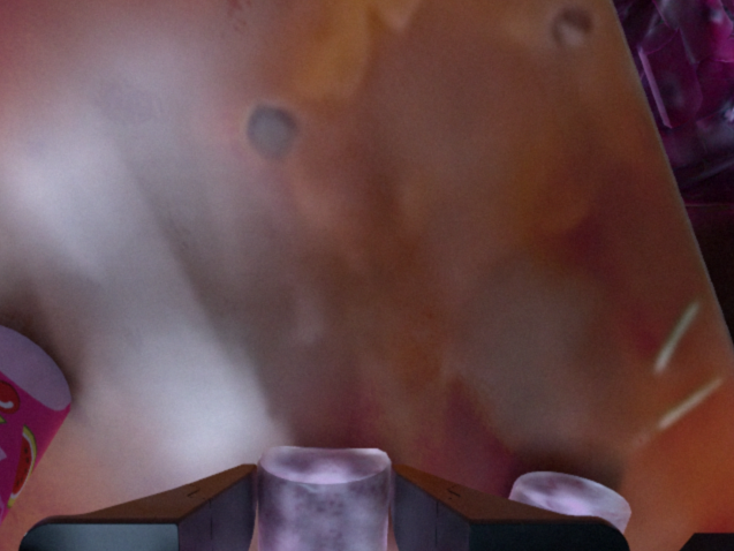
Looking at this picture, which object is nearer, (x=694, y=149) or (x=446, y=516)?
(x=446, y=516)

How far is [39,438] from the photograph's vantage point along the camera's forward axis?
0.611ft

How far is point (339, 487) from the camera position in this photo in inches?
7.12

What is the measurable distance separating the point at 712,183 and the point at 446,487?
478mm

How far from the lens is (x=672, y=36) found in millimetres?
496

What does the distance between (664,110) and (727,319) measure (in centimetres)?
15.3

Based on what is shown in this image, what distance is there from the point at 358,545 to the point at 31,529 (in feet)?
0.30

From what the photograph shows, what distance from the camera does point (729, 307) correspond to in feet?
1.63

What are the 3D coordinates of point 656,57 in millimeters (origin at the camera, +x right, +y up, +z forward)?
(193, 147, 494)

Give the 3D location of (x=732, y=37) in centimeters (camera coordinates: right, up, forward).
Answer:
(25.6, 16.7, 52.1)

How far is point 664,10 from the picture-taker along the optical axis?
0.49 m

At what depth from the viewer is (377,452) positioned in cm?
19.5

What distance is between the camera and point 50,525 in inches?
4.89

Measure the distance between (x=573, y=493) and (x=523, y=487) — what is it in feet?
0.05

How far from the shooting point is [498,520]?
13.0cm

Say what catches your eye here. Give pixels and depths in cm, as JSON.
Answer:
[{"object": "bare tube", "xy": [323, 506], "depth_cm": 18.2}]
